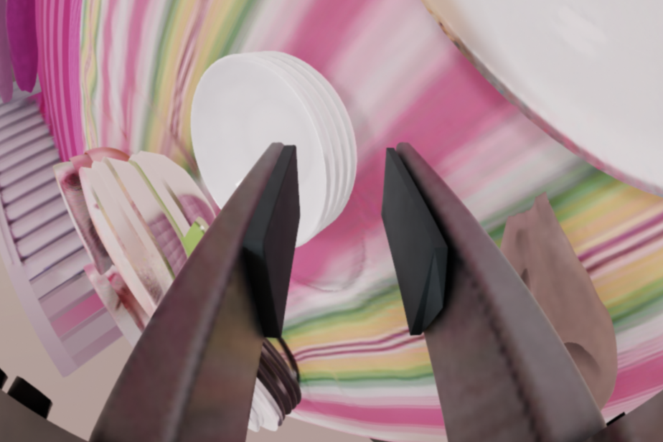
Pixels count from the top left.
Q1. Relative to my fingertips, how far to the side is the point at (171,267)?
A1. left: 9.6 cm

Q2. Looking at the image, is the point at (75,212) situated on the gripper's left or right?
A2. left

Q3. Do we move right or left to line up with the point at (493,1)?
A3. right

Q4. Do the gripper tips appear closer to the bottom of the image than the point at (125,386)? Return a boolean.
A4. false

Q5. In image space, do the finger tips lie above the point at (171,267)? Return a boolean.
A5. true

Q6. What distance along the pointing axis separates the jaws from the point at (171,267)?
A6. 4.5 cm

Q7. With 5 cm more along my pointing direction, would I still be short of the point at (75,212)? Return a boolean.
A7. true

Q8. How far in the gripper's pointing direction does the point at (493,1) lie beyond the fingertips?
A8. 0.7 cm

